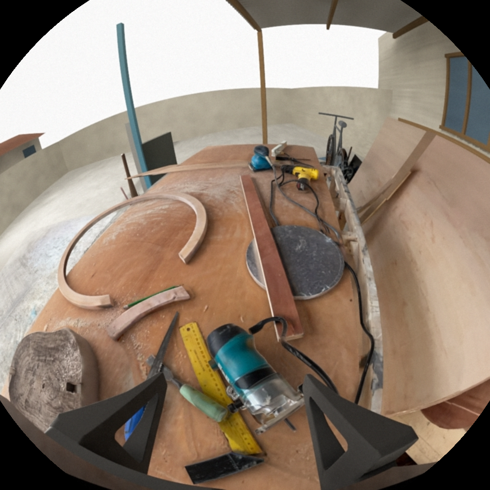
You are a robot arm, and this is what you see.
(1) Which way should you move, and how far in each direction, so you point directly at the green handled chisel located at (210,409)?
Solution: Left 1.7 in and down 7.1 in.
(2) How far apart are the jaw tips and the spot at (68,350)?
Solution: 16.1 in.
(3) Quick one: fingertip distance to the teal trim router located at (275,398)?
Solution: 6.6 in.
